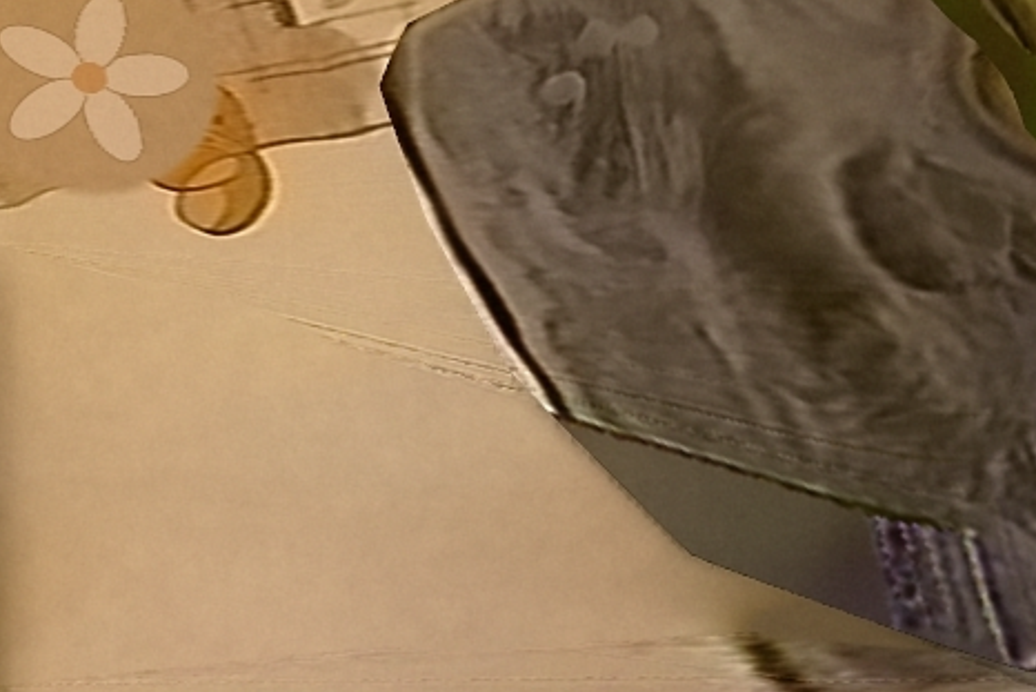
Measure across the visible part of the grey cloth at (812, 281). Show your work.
Actual size ≈ 32.3 cm
Edges: (589, 452), (1022, 121)
Size in the image = √((1022 − 589)² + (452 − 121)²) = 545 px
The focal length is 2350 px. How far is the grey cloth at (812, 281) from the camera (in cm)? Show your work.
Depth = focal length × actual size / size in the image = 2350 × 32.3 / 545 = 139.3 cm
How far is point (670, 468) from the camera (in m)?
1.389
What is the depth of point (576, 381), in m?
1.402
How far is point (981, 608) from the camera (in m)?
1.381
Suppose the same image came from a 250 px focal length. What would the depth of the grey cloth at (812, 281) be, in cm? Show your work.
Depth = focal length × actual size / size in the image = 250 × 32.3 / 545 = 14.8 cm
